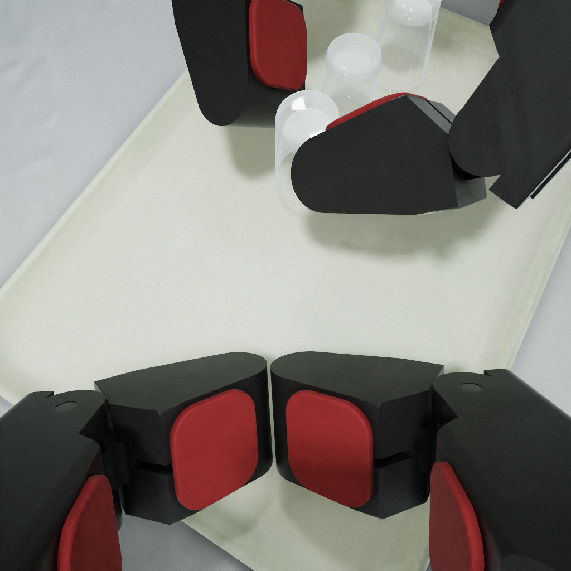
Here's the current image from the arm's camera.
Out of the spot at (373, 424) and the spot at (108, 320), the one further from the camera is the spot at (108, 320).
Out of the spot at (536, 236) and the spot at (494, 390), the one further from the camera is the spot at (536, 236).
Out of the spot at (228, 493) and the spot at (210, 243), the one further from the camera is the spot at (210, 243).
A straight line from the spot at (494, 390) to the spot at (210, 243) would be 0.140 m long.
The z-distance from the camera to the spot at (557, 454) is 0.099 m.
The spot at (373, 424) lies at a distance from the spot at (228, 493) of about 0.054 m.
